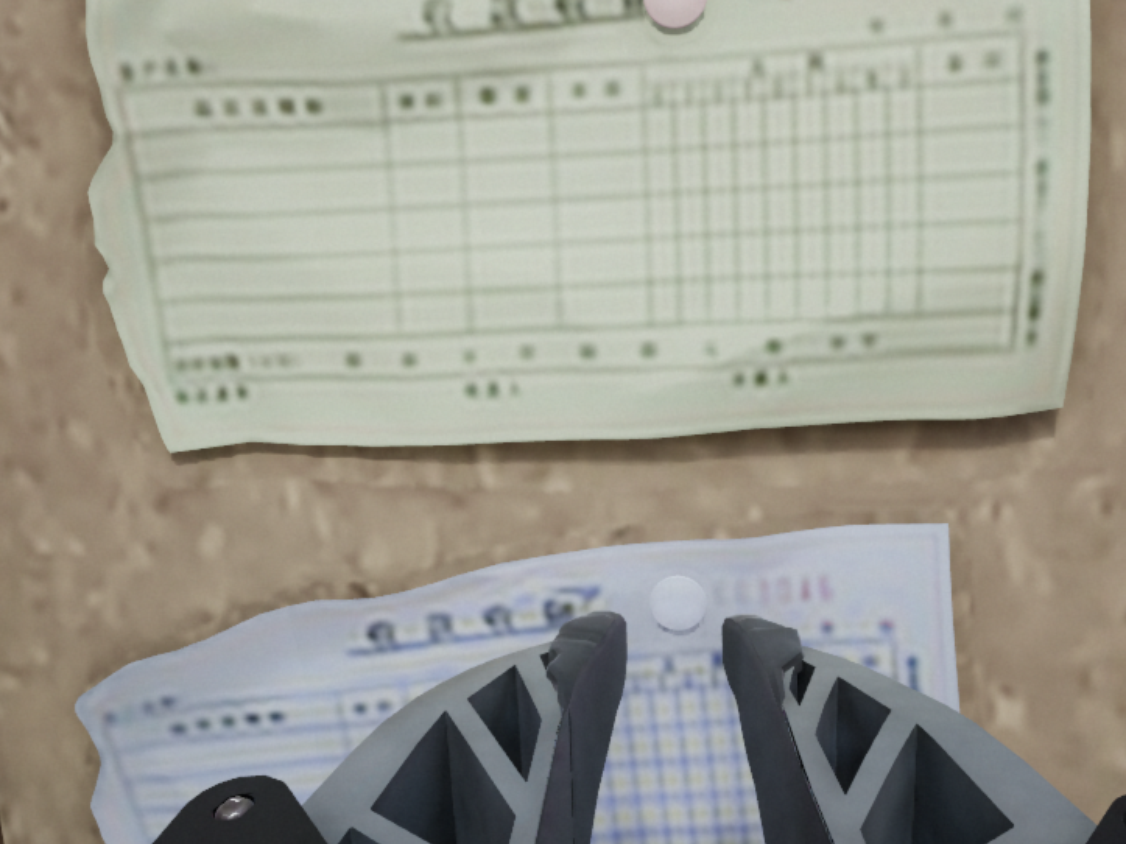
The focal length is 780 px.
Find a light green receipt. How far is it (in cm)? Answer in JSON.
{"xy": [743, 270], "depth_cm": 13.4}
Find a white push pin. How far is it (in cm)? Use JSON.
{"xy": [678, 597], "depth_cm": 14.4}
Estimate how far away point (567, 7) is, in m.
0.13
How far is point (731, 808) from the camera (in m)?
0.15
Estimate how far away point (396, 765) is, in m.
0.07
